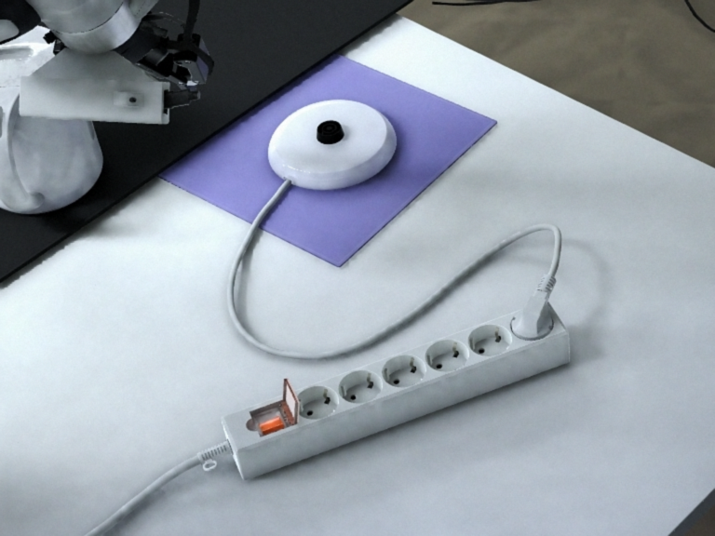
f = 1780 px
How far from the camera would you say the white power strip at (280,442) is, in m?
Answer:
1.57 meters
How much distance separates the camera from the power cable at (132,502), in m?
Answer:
1.57 meters
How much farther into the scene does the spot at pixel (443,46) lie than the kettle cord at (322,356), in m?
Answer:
0.33 meters
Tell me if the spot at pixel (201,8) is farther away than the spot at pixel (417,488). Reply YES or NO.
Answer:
YES
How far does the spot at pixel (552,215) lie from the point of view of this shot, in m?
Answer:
1.78 meters
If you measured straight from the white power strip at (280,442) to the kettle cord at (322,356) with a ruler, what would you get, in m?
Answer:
0.13 meters
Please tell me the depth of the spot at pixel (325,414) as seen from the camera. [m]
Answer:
1.60 meters
